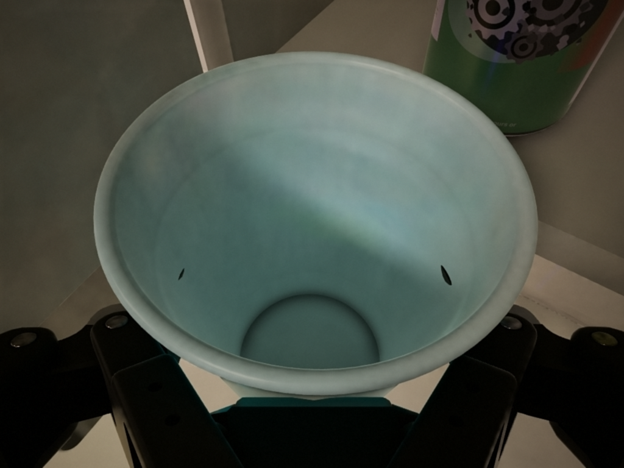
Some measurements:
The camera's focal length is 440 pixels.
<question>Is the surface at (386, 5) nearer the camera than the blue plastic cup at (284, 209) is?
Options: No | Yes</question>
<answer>No</answer>
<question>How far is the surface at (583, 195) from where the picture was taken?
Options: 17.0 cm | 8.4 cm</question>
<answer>17.0 cm</answer>
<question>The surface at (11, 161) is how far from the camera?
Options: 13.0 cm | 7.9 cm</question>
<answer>13.0 cm</answer>
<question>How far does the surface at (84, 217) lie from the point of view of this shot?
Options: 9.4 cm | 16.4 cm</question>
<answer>16.4 cm</answer>
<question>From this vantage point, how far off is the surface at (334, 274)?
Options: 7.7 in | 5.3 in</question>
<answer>7.7 in</answer>
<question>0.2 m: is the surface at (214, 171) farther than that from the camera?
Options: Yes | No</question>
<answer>No</answer>
